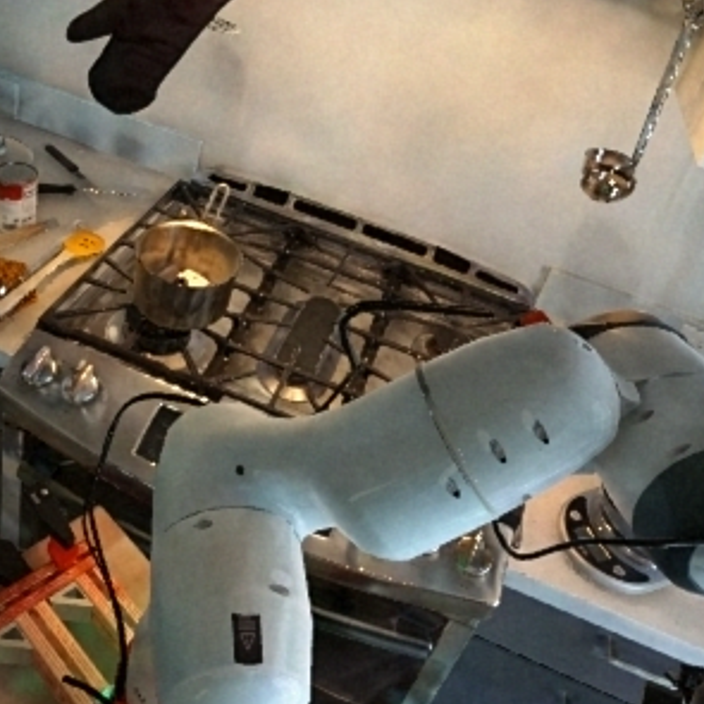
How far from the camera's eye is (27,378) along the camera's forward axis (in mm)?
1120

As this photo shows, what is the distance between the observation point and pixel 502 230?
62.11 inches

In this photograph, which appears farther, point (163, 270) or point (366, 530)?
point (163, 270)

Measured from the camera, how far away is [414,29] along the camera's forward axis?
1.375 m

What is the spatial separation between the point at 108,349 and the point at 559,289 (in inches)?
35.00

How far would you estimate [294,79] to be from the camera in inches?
58.51

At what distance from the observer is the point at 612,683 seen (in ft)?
4.240

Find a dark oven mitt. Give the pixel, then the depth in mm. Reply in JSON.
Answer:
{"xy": [144, 48], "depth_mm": 1157}

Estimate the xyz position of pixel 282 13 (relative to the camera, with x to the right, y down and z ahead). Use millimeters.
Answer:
(-132, -645, 1410)

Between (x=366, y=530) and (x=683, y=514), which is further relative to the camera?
(x=366, y=530)

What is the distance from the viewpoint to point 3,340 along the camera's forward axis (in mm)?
1198

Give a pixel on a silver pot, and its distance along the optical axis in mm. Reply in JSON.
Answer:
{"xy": [215, 256], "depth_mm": 1323}

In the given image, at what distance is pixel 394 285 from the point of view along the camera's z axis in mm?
1556

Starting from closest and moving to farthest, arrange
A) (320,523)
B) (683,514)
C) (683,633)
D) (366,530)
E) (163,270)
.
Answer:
(683,514) → (366,530) → (320,523) → (683,633) → (163,270)

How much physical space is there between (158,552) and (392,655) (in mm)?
799

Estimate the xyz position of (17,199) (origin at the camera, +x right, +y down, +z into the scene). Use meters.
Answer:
(-0.596, -0.273, 1.334)

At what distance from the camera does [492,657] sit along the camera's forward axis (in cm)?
133.2

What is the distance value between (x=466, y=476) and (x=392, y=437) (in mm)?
51

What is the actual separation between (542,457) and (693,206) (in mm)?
1111
